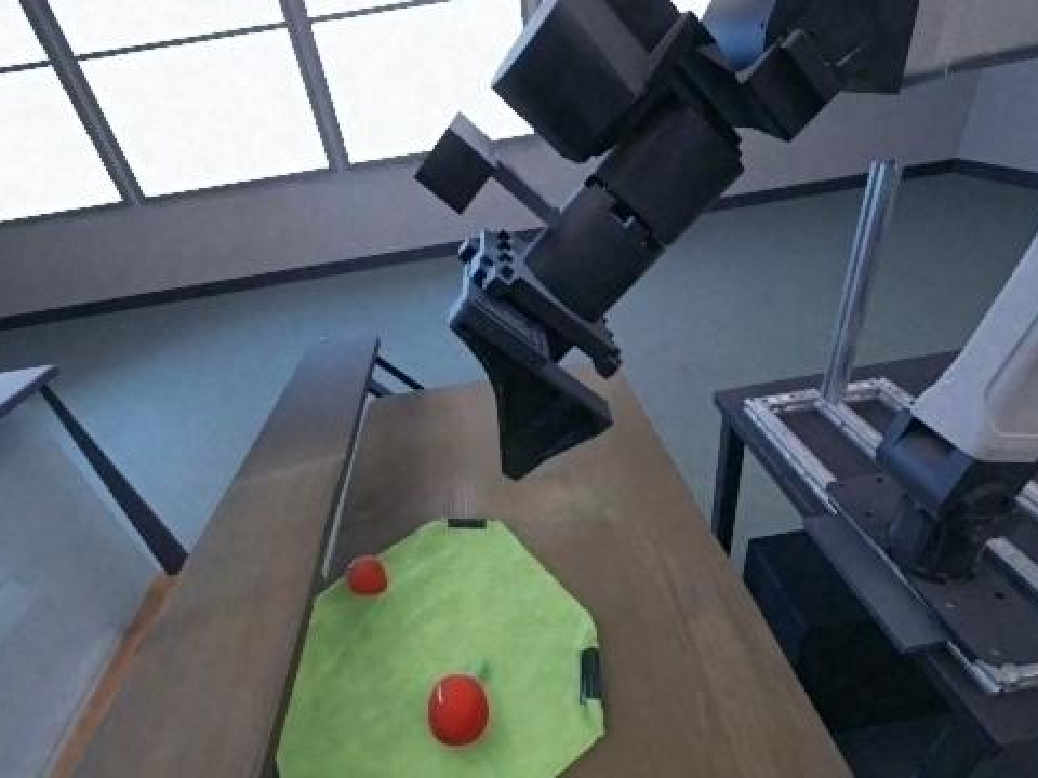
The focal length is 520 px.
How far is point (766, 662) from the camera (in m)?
0.448
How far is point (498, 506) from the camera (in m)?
0.648
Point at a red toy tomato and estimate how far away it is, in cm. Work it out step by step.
Location: (453, 703)
Endpoints: (428, 701), (488, 701)
Apparent size = 488 - 428 = 60 px
Actual size ~ 4.8 cm
Depth = focal length * actual size / apparent size = 520 * 4.8 / 60 = 41.6 cm
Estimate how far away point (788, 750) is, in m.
0.392
